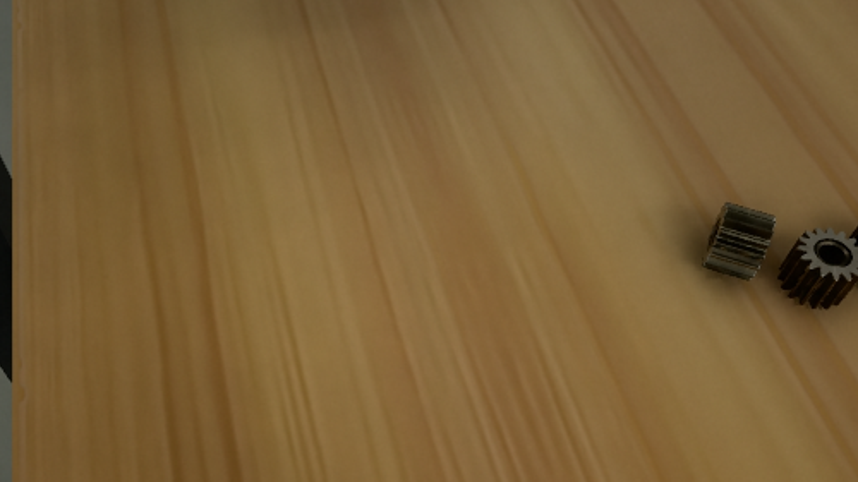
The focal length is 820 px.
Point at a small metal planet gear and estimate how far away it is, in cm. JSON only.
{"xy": [829, 282], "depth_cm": 21.4}
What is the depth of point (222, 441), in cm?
19.6
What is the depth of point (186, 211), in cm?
23.5
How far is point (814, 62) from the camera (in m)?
0.281
